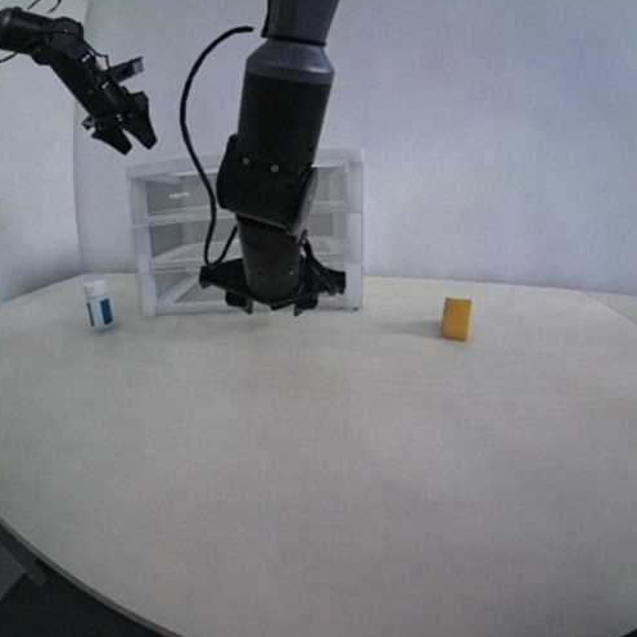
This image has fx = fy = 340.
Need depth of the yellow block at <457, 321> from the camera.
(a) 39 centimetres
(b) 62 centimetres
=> a
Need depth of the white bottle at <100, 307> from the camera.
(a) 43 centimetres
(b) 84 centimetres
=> a
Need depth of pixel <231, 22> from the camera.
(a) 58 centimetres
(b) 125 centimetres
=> a
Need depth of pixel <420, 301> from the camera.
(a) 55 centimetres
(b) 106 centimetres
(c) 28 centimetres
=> a
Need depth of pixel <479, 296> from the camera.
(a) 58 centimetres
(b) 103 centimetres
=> a
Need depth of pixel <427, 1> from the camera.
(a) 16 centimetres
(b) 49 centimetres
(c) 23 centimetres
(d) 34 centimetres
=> b
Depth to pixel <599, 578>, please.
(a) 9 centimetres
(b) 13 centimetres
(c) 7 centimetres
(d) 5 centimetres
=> a
